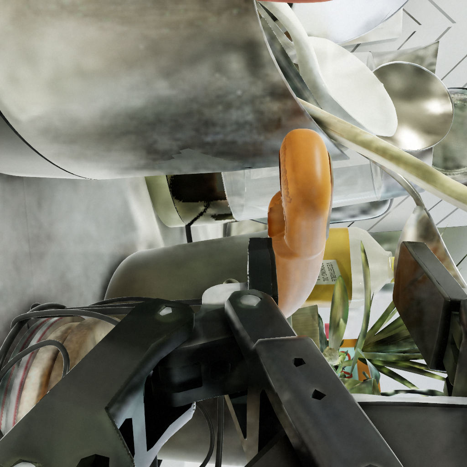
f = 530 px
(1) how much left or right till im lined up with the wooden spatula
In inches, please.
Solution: right: 0.8 inches
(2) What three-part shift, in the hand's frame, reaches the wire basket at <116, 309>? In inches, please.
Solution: left: 3.3 inches, down: 1.9 inches and forward: 2.2 inches
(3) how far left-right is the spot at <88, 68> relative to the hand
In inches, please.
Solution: left: 2.9 inches
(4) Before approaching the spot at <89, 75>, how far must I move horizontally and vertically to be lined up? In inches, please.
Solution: left: 3.0 inches and up: 2.2 inches
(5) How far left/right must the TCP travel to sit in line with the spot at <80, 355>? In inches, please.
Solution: left: 3.8 inches
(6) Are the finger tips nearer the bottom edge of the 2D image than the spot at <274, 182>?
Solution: yes
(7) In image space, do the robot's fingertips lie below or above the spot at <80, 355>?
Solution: above
